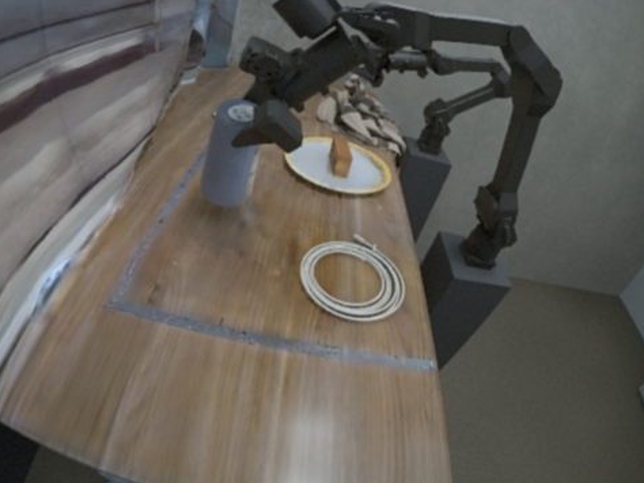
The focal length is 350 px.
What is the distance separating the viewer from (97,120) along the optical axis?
1.653 ft

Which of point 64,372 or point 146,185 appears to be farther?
point 146,185

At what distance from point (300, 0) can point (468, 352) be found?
165.8cm

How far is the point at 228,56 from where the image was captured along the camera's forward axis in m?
1.207

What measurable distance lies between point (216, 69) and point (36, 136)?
1045 mm

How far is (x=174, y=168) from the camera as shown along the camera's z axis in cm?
68.6

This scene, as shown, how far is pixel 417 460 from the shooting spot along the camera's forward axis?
352mm

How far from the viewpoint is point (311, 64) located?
38.8cm

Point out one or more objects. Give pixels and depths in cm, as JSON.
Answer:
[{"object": "white coiled cord", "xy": [307, 285], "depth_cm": 52.4}, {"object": "orange brick block", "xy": [338, 147], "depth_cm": 78.8}]

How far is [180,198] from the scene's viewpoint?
0.618 m

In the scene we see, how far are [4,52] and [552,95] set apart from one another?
756 mm

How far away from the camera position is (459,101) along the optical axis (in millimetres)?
937

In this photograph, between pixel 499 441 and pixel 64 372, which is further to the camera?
pixel 499 441

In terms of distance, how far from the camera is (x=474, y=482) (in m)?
1.066

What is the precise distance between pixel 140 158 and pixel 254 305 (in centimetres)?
46.3

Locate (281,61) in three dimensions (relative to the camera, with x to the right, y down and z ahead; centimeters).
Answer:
(-4.9, -21.5, 38.2)

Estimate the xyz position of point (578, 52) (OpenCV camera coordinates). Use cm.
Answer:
(121.0, -89.6, 118.0)

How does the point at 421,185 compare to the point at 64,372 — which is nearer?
the point at 64,372
